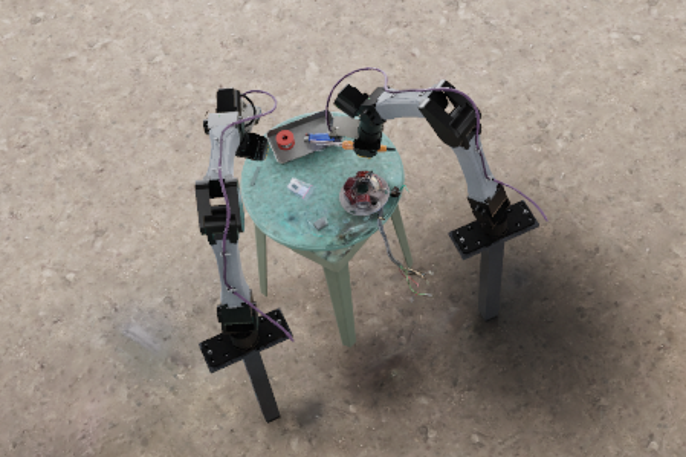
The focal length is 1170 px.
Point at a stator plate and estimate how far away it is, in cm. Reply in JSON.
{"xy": [379, 196], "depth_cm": 292.7}
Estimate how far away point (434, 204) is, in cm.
349.1
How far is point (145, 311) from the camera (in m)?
3.358
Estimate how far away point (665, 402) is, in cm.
311.8
